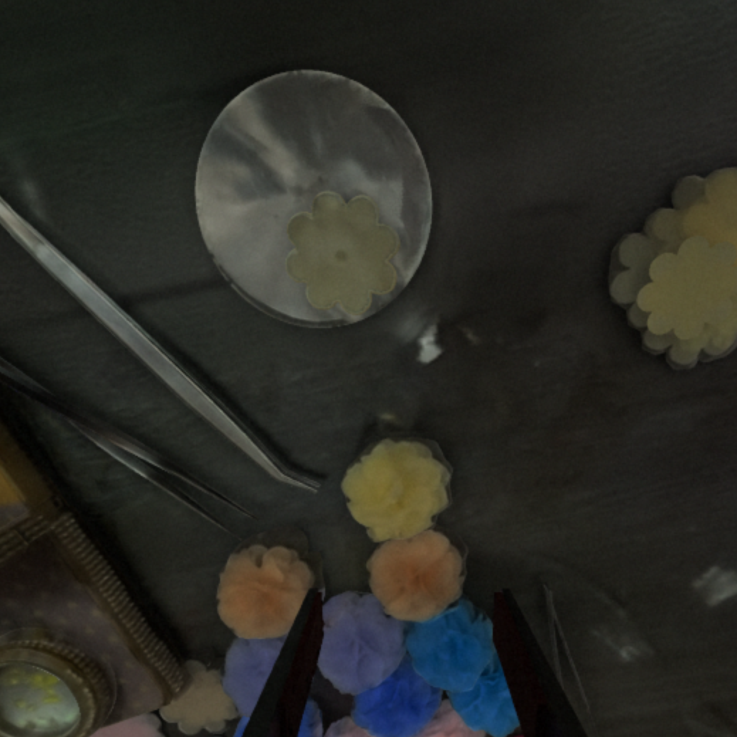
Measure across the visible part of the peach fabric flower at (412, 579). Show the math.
Physical size ≈ 5.0 cm
Opposite edges: (372, 593), (465, 563)
Size in the image = √((465 - 372)² + (593 - 563)²) = 98 px
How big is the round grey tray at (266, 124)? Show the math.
Physical size ≈ 9.6 cm
Opposite edges: (195, 198), (431, 198)
Size in the image = 431 - 195 = 236 px
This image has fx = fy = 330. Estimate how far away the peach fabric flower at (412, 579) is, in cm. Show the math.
Distance from the camera = focal length · physical size / size in the image = 330 · 5.0 / 98 = 16.8 cm
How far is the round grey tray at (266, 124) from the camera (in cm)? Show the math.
Distance from the camera = focal length · physical size / size in the image = 330 · 9.6 / 236 = 13.4 cm
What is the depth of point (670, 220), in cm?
13.3
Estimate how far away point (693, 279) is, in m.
0.132
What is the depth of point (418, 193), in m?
0.134
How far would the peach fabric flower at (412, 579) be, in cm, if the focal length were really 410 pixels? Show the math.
Distance from the camera = focal length · physical size / size in the image = 410 · 5.0 / 98 = 20.9 cm
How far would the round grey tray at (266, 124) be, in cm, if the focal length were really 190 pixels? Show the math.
Distance from the camera = focal length · physical size / size in the image = 190 · 9.6 / 236 = 7.7 cm
